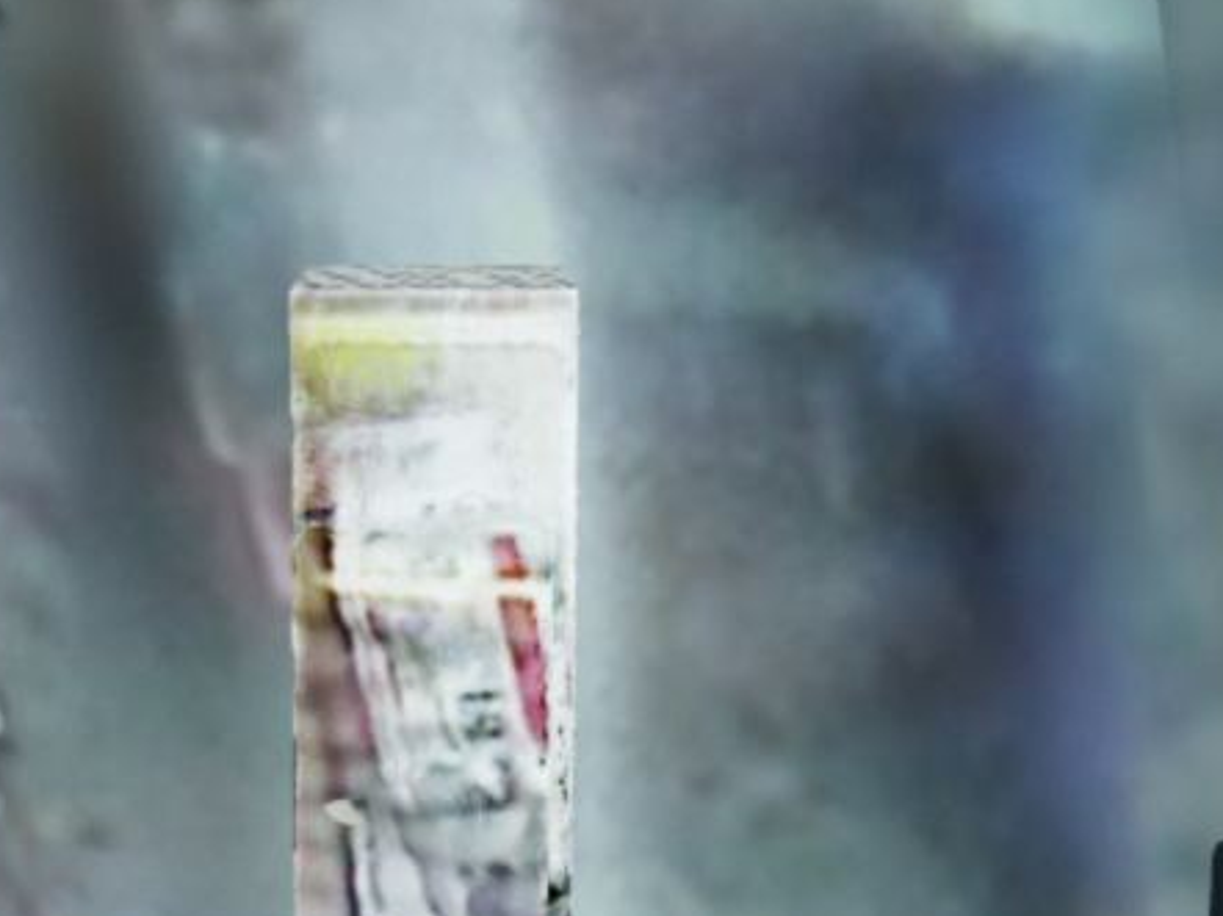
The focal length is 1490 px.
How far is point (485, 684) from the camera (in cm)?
19.9
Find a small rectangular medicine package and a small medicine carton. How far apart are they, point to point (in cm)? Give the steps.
Small rectangular medicine package: pixel (438, 853), depth ≈ 20.1 cm
Small medicine carton: pixel (460, 394), depth ≈ 19.7 cm
Difference across the image ≈ 6.2 cm
Depth difference = 20.1 − 19.7 = 0.4 cm
Total distance = √(difference across the image² + depth difference²) = √(6.2² + 0.4²) = 6.2 cm
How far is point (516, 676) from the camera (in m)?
0.199
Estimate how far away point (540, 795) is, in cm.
20.0
